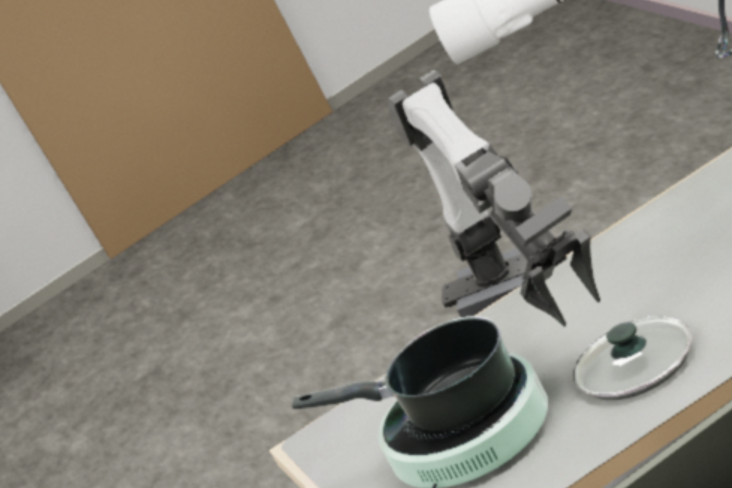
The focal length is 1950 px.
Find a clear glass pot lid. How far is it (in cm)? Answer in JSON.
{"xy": [623, 349], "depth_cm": 303.5}
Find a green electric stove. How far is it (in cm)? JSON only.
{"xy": [409, 449], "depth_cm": 301.4}
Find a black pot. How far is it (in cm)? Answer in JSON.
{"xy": [454, 389], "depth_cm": 294.5}
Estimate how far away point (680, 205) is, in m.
3.409
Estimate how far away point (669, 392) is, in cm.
296.5
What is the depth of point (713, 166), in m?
3.469
